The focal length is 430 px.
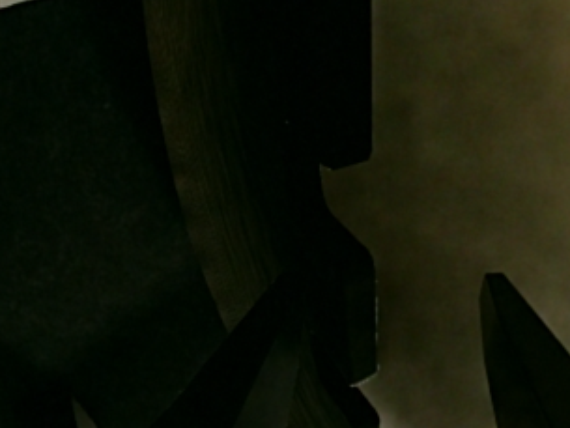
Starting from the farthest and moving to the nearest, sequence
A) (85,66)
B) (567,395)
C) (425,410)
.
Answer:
(85,66), (425,410), (567,395)

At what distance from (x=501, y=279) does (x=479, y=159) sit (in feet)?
0.457

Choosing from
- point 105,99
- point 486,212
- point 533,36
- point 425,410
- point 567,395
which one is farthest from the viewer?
point 105,99

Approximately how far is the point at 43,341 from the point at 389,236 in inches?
28.55

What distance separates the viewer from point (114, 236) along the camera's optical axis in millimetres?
710

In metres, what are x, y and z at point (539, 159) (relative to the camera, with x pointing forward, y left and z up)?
(0.170, -0.114, 0.023)

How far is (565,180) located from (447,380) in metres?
0.199

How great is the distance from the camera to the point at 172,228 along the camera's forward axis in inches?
29.87

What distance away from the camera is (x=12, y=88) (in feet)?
1.718

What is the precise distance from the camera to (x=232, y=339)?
0.080 m

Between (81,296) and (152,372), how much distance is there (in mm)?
261

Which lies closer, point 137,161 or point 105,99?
point 105,99

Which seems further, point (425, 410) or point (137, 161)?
point (137, 161)

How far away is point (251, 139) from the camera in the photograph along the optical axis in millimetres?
107

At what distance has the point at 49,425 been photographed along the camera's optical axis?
71.6 cm

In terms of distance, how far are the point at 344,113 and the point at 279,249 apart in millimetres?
58

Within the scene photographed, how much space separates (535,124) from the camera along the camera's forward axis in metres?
0.166

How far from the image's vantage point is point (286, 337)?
8.6cm

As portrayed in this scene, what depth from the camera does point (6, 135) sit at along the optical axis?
0.549 meters

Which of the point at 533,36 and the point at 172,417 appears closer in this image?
the point at 172,417

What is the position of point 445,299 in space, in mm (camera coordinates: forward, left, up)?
(269, -104, -59)

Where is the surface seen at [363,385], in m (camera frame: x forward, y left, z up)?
(0.449, -0.078, -0.192)

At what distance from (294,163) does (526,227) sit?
0.156 meters
